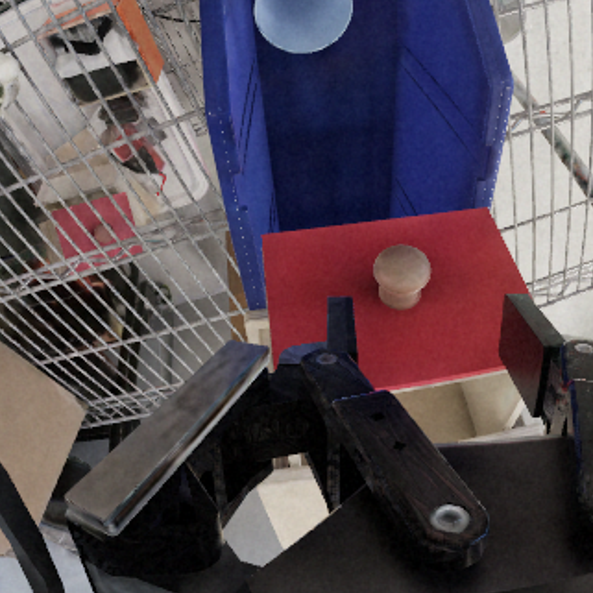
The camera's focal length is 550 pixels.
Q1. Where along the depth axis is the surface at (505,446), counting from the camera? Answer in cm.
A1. 9 cm.

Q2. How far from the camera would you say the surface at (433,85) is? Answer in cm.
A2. 30 cm.

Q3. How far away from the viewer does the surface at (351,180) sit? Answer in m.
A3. 0.43 m.

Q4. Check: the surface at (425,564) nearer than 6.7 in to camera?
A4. Yep.

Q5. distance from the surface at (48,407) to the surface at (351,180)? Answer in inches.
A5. 18 in.

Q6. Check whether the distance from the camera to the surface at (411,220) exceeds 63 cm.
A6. Nope.

